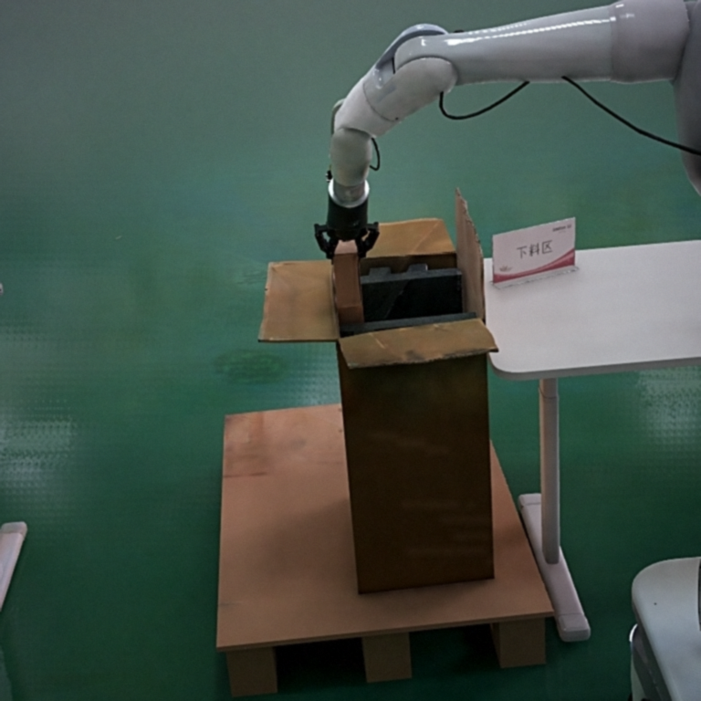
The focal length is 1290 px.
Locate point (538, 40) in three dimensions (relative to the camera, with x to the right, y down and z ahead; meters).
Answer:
(0.273, -0.451, 1.881)

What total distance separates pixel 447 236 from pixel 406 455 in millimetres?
548

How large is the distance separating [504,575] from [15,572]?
3.821 feet

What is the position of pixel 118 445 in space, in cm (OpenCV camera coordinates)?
(-64.1, 26.3, 356.7)

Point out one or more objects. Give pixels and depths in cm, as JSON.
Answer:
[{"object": "sign holder", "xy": [558, 251], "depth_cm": 275.9}, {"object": "large cardboard box", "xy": [407, 426], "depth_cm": 245.9}]

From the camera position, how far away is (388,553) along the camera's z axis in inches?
101.28

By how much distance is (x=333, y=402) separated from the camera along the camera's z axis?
3714 mm

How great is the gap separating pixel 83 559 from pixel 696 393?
1722 millimetres

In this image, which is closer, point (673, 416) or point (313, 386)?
point (673, 416)

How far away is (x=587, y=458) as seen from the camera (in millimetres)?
3308

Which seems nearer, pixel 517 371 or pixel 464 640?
pixel 517 371

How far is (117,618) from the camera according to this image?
111.24 inches

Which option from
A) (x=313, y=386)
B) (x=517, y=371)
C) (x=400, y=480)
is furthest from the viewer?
(x=313, y=386)

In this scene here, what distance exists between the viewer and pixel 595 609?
272.6cm

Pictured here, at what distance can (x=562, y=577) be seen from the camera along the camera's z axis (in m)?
2.77

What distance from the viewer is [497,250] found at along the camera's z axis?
2.69 meters

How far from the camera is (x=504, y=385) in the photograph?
146.77 inches

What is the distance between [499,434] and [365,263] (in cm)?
91.1
